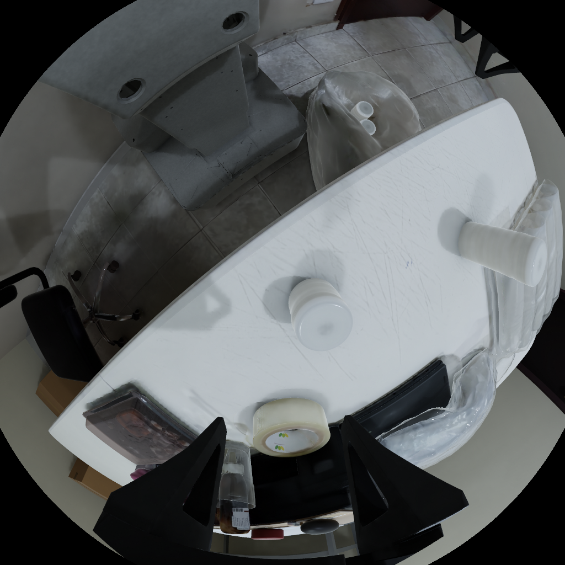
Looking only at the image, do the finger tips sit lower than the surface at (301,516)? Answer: no
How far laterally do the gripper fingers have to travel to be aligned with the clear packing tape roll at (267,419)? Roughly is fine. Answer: 0.02 metres left
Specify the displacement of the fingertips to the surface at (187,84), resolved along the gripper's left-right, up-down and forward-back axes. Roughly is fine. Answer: 0.14 metres left, 0.33 metres up and 0.21 metres forward
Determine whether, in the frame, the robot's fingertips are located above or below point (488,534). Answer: above
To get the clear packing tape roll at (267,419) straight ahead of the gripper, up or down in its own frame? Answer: down
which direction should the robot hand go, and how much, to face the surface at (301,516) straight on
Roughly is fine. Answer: 0.03 metres right and 0.29 metres down
